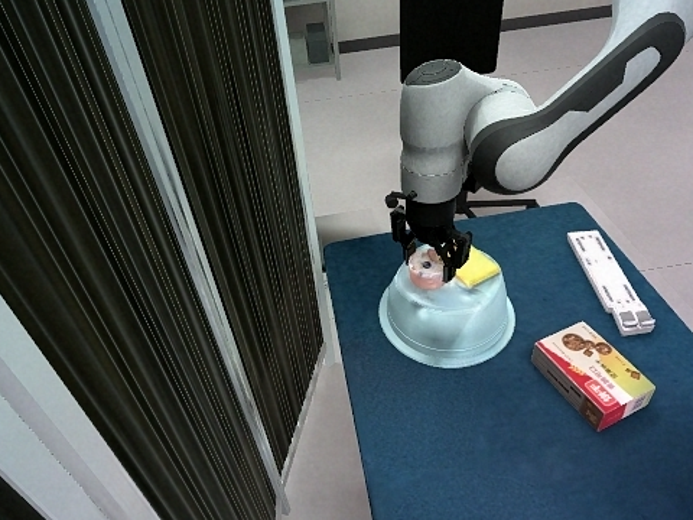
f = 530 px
line length the white folding stand @ column 611, row 273 to the spot at pixel column 685, row 19: 55.1 cm.
the light blue upturned basin @ column 417, row 317 vs the spot at pixel column 494, row 39 nearer: The light blue upturned basin @ column 417, row 317.
point-to-point distance the spot at pixel column 643, row 382–the spot at pixel column 559, row 353: 12.1 cm.
the white folding stand @ column 611, row 273 camera range: 100.7 cm.
estimated depth of the round toy cake @ column 420, row 267: 86.2 cm.
the spot at pixel column 526, row 165 distance to camera: 60.6 cm.
distance camera to the spot at pixel column 494, row 80: 68.0 cm.
the spot at pixel column 559, row 353 depth estimate: 84.0 cm.
